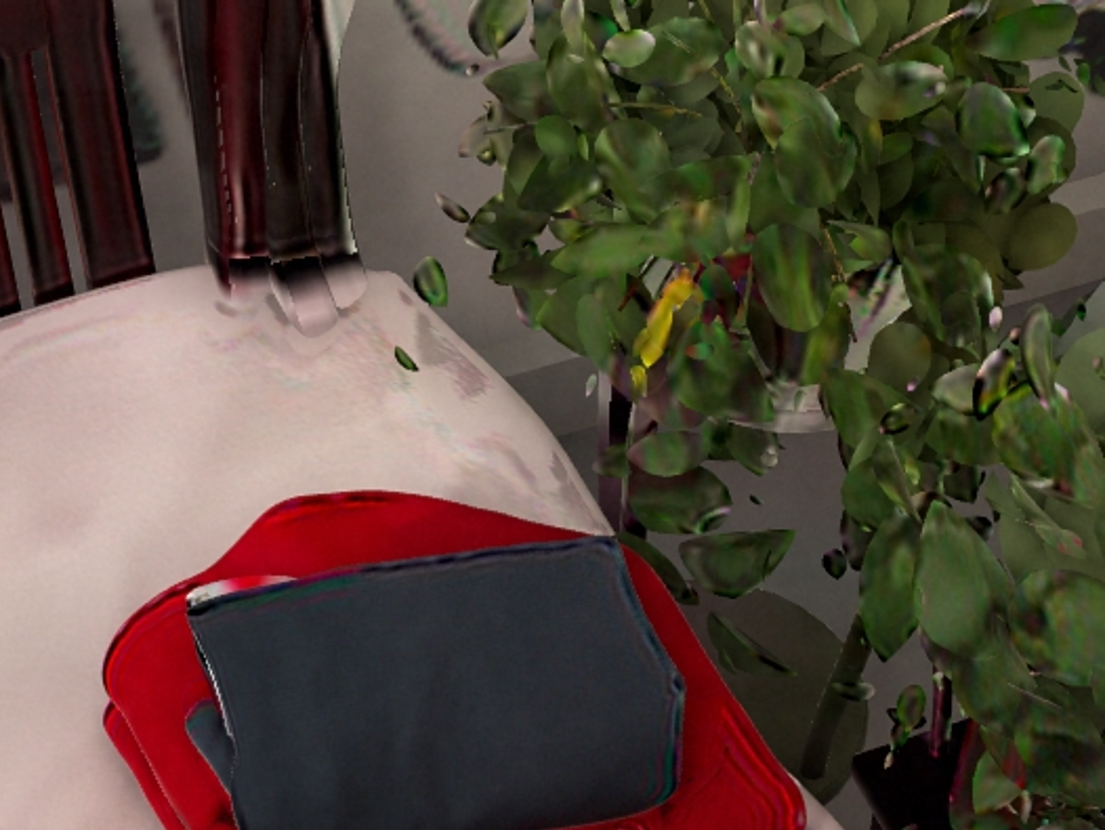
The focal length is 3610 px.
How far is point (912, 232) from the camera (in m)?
2.391
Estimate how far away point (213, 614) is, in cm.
232.4
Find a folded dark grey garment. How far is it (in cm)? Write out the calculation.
Pixel: (347, 688)
Edges: (187, 730), (678, 672)
Span in pixels = √((678 − 187)² + (730 − 672)²) = 494 px
Real span ≈ 31.7 cm
Distance = focal length × real span / span in pixels = 3610 × 31.7 / 494 = 231.7 cm
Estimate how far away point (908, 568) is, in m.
2.281
